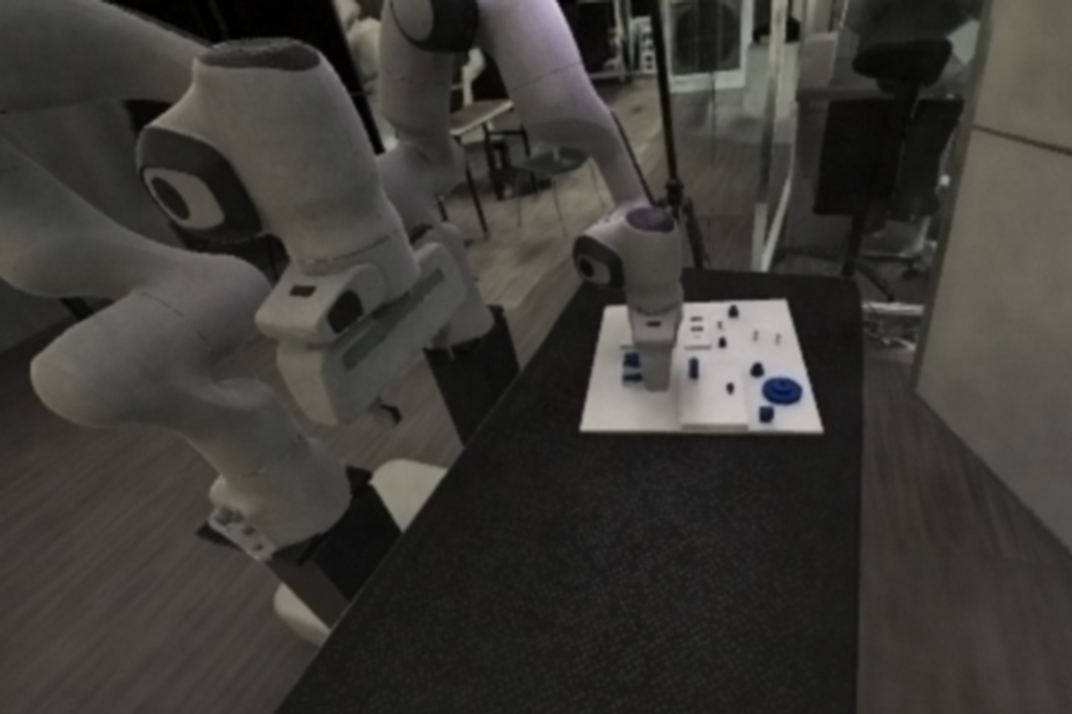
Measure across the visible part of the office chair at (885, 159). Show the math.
Physical size ≈ 43.6 cm
Endpoints: (823, 137), (936, 178)
Apparent size = √((936 - 823)² + (178 - 137)²) = 120 px
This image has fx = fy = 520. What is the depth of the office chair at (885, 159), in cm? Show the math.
Depth = focal length × physical size / apparent size = 520 × 43.6 / 120 = 188.9 cm
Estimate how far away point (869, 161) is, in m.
2.002
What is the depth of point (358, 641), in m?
0.646
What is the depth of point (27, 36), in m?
0.394
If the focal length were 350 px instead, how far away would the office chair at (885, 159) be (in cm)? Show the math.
Depth = focal length × physical size / apparent size = 350 × 43.6 / 120 = 127.2 cm
